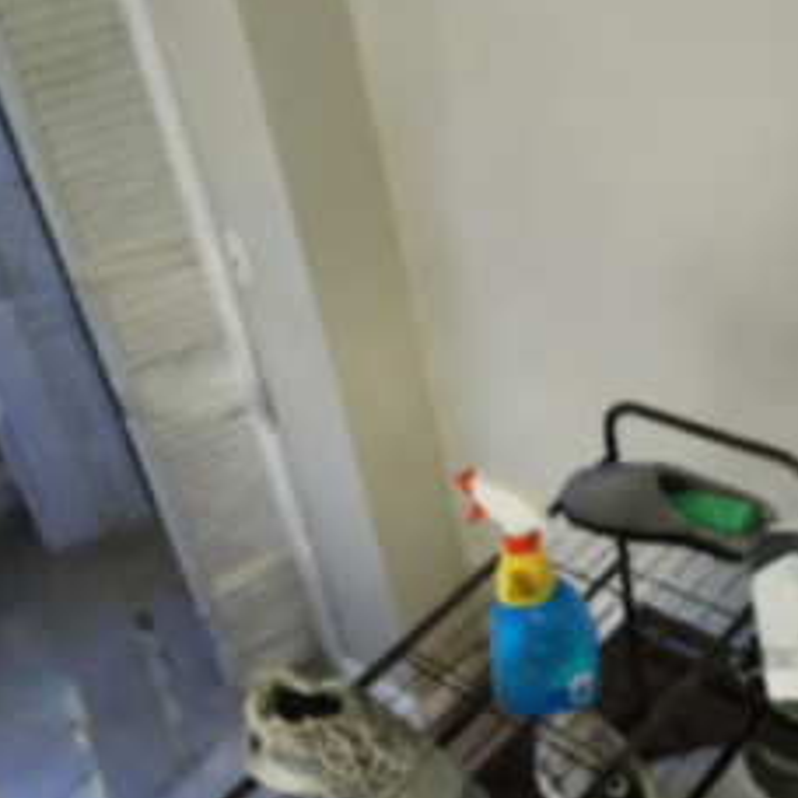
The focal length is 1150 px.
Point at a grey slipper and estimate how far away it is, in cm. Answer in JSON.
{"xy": [600, 491], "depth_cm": 133.2}
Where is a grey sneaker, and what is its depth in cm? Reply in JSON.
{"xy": [365, 743], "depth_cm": 104.0}
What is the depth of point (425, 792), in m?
1.03
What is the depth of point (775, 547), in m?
1.02
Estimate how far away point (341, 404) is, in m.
2.13
